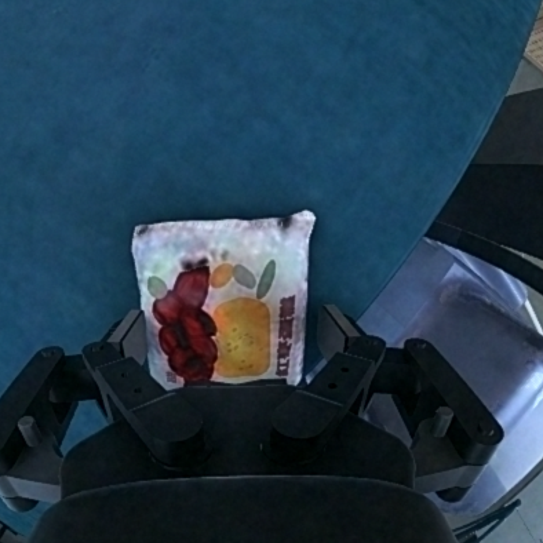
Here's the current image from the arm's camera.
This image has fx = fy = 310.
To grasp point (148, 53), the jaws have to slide left.
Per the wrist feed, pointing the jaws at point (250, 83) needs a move up.
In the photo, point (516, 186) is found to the right of the gripper.
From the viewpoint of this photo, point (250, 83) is 5 in away.
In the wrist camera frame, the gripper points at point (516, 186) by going up.
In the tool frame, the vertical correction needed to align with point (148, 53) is 6 in up.
